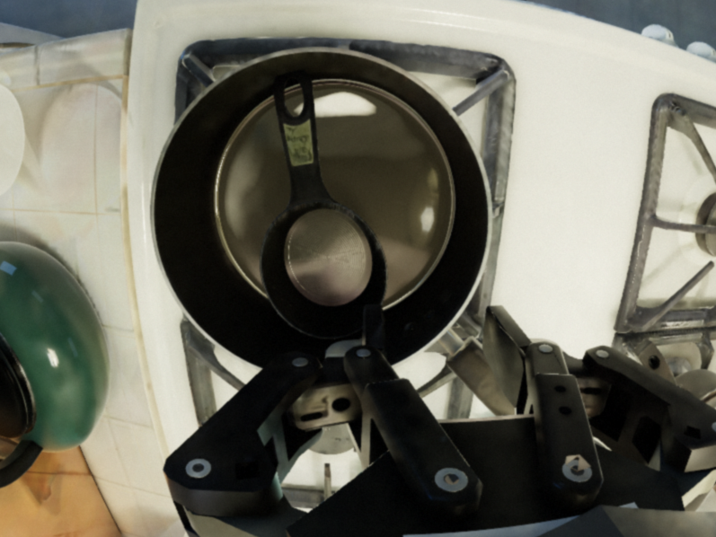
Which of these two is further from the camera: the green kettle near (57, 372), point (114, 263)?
Farther: point (114, 263)
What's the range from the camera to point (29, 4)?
Looks like 1.008 m.
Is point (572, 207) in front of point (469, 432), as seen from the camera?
No
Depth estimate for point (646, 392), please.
Roughly 0.093 m.
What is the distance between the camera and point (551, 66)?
That's 0.278 m.
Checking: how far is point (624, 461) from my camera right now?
Around 0.074 m.
